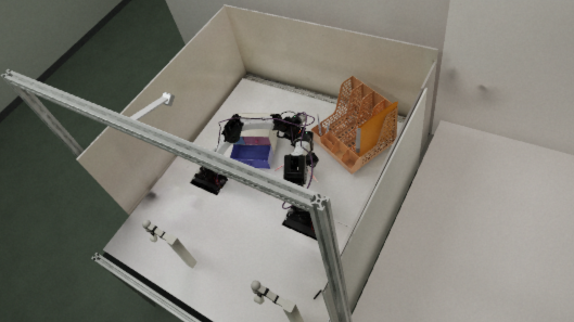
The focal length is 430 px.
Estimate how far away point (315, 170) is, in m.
2.315
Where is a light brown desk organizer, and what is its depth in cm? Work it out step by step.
Pixel: (344, 157)
Edge pixels: (335, 159), (380, 94)
Size in pixels = √((380 − 335)² + (159 − 94)²) = 79 px
Physical size ≈ 41.0 cm
Distance from the camera = focal length × physical size ÷ size in pixels = 430 × 41.0 ÷ 79 = 223.2 cm
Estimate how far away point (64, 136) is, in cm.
199.4
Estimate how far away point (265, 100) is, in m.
2.730
